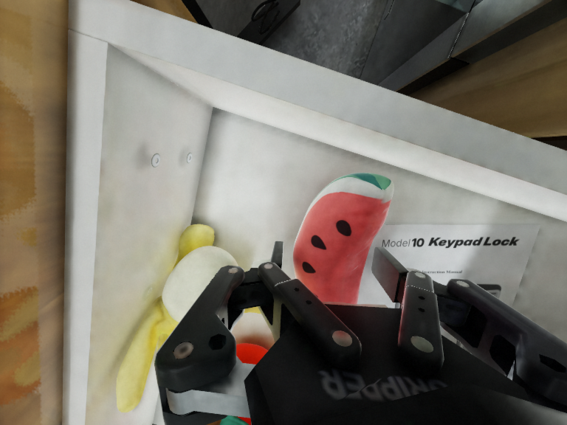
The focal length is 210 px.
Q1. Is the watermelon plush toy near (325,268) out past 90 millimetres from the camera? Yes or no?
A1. Yes

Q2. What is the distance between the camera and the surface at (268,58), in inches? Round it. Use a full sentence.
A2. The surface at (268,58) is at a depth of 3 inches.

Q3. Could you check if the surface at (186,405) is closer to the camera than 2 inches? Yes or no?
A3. No

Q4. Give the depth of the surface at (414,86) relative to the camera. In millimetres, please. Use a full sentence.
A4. The surface at (414,86) has a depth from the camera of 313 millimetres.

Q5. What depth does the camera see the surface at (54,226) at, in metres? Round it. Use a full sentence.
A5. Seen from the camera, the surface at (54,226) lies at a depth of 0.08 metres.

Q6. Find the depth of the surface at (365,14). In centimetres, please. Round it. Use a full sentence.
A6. From where the picture was taken, the surface at (365,14) is about 72 centimetres away.

